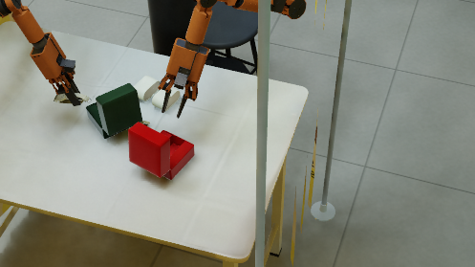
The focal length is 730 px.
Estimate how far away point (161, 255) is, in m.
2.594
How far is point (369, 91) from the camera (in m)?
3.129
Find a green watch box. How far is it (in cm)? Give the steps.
Position in the image: (126, 109)
Endpoints: (107, 91), (124, 130)
Apparent size = sqrt((124 - 107)^2 + (130 - 91)^2) = 43 px
True size ≈ 11.5 cm
Depth = focal length * true size / apparent size = 730 * 11.5 / 43 = 195.2 cm
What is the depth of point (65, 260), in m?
2.590
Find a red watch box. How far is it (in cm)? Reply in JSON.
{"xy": [144, 152], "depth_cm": 177.6}
